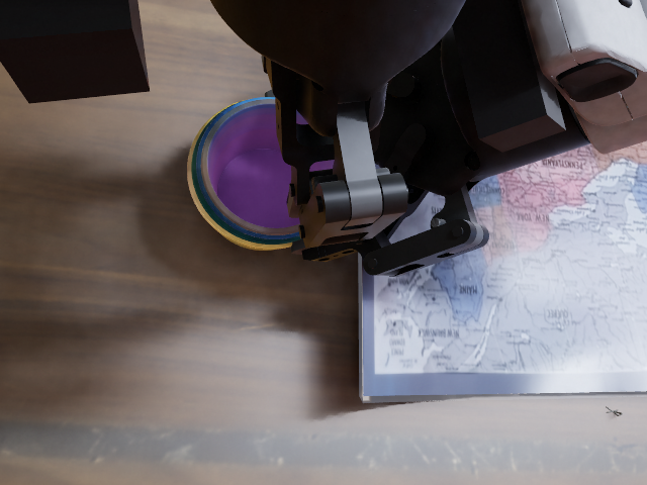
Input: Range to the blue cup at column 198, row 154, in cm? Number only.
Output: 35.5
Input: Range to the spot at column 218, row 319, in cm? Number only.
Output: 39.2
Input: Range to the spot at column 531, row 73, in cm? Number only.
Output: 23.2
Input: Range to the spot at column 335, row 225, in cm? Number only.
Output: 20.0
